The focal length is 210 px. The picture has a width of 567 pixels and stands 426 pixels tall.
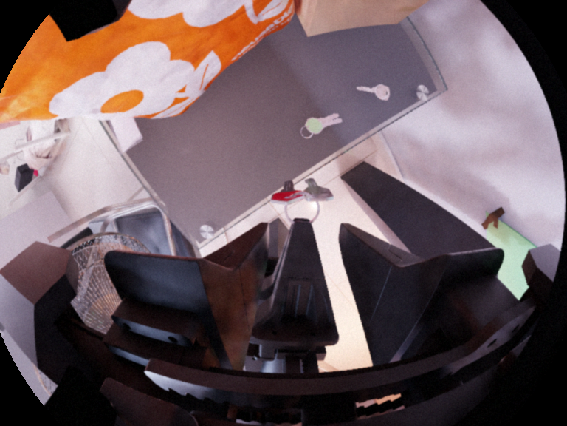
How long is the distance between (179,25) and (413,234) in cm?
53.7

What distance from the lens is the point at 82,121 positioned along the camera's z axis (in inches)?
30.90

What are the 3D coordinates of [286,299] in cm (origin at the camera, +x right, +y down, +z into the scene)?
(0.2, 5.5, 12.7)

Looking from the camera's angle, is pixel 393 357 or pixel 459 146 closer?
pixel 393 357

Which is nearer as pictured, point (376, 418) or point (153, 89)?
point (376, 418)

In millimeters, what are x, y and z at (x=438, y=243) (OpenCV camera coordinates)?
(324, 64, 357)

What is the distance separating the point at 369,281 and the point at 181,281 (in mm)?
65

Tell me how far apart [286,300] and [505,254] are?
0.60 m

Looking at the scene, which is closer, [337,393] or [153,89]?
[337,393]

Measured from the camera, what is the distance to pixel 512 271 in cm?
30.0

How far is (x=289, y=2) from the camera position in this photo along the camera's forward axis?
166 mm

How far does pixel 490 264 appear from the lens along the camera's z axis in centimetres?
3.7

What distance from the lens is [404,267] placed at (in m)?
0.05

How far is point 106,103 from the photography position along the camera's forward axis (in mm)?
137

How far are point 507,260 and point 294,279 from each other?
0.61 metres

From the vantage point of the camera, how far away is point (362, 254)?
0.08 meters

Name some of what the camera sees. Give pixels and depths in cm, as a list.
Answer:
- keys (318, 194): 13.1 cm
- key (380, 90): 28.3 cm
- white rectangular sheet (126, 139): 30.5 cm

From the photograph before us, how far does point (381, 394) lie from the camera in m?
0.03
